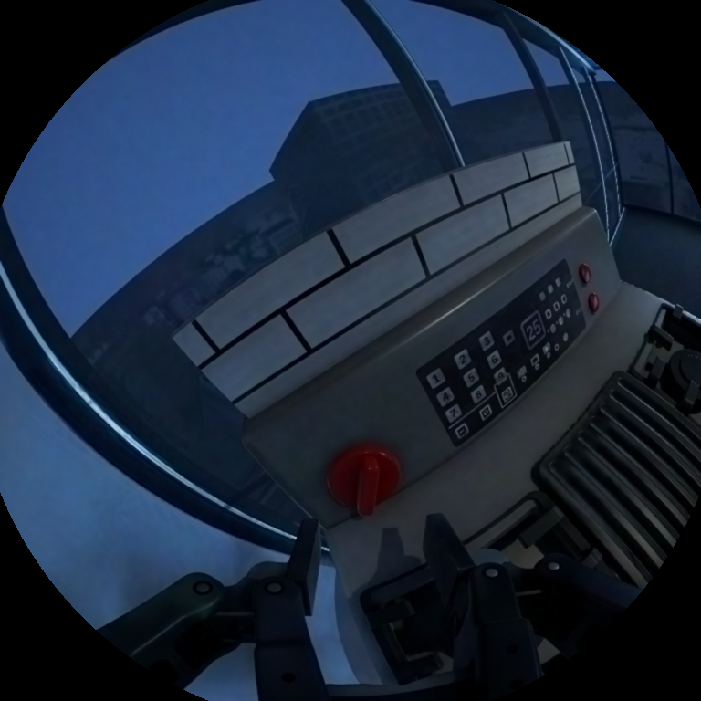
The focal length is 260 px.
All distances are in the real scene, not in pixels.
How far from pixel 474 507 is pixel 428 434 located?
2.12 inches

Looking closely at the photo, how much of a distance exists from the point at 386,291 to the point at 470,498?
0.130m

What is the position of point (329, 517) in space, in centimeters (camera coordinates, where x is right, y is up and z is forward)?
(-1.3, -11.0, 14.6)

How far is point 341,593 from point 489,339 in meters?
0.537

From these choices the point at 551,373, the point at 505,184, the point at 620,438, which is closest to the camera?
the point at 620,438

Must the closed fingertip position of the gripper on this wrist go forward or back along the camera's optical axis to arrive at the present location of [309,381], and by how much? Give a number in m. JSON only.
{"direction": "forward", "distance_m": 0.056}

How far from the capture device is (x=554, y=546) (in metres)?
0.088

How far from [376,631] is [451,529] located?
0.089 metres

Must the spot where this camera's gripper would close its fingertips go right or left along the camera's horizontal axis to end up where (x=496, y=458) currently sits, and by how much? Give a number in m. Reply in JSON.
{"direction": "right", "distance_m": 0.081}

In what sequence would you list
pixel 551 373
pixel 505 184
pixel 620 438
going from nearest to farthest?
pixel 620 438
pixel 505 184
pixel 551 373

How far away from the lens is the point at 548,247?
0.141m

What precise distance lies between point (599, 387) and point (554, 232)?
0.122 metres

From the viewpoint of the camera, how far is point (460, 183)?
0.121 m

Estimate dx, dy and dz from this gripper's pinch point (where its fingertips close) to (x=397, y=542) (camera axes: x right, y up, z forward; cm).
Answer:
(1.8, -3.7, 3.2)

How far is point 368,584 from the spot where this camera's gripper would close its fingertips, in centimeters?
6.1

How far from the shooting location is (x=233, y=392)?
0.136 meters

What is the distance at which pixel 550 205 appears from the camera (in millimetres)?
147

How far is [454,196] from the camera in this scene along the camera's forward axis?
4.87 inches

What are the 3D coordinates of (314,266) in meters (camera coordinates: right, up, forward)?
(-0.017, 0.040, 0.120)

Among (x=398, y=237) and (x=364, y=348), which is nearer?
(x=398, y=237)

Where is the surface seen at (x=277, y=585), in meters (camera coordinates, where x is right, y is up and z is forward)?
(-0.019, -0.061, 0.046)

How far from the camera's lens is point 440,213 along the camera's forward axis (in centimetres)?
12.6

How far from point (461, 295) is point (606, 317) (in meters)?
0.165

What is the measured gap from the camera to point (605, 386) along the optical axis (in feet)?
0.374

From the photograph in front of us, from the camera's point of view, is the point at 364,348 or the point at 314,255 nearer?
the point at 314,255

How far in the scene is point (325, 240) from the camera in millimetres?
116
